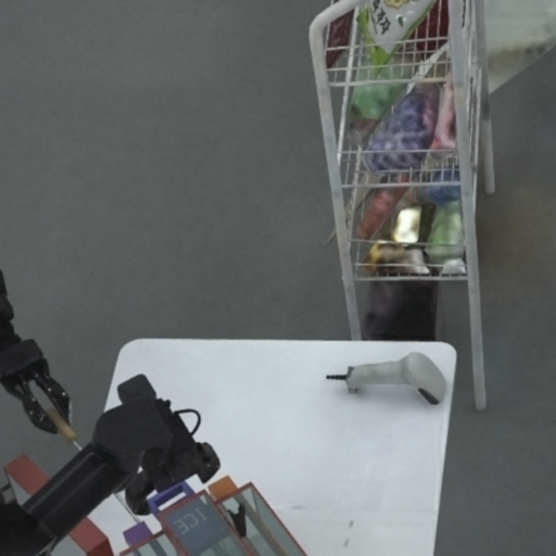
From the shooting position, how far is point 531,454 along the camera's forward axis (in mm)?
4381

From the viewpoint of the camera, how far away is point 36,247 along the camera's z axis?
503.5 cm

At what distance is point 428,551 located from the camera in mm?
3326

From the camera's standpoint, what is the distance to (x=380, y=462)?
3466 mm

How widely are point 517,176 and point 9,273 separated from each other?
123.2cm

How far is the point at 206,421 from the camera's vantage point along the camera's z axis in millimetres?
3582

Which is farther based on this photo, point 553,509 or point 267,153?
point 267,153

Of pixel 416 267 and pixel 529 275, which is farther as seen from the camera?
pixel 529 275

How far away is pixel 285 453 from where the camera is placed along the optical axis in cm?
350.8

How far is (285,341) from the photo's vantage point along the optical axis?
368.5cm

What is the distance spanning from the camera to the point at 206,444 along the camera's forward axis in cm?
317.3

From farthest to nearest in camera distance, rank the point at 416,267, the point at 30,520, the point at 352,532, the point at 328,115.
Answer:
the point at 416,267
the point at 328,115
the point at 352,532
the point at 30,520

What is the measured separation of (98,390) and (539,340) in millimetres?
989

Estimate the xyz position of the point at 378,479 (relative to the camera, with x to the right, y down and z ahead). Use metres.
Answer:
(0.166, 0.332, 3.441)

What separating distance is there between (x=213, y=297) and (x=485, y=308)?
24.98 inches

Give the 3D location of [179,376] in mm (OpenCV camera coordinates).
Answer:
(-172, 172, 3664)

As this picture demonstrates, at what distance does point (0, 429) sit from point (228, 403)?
1.177 meters
